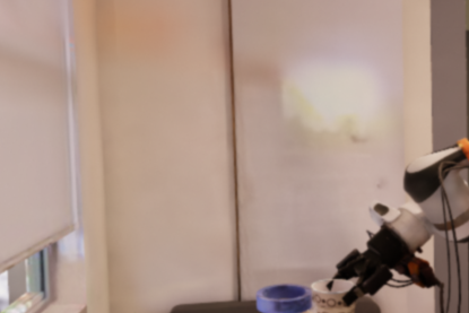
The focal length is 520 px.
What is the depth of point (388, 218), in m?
1.059
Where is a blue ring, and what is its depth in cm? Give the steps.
Pixel: (296, 302)
Edge pixels: (256, 299), (311, 299)
Apparent size = 311 - 256 = 55 px
True size ≈ 9.4 cm
Depth = focal length × true size / apparent size = 520 × 9.4 / 55 = 88.9 cm
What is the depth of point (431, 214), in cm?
97.5
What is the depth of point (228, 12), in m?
2.360
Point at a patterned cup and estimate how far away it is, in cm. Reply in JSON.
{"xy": [327, 297], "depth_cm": 100.2}
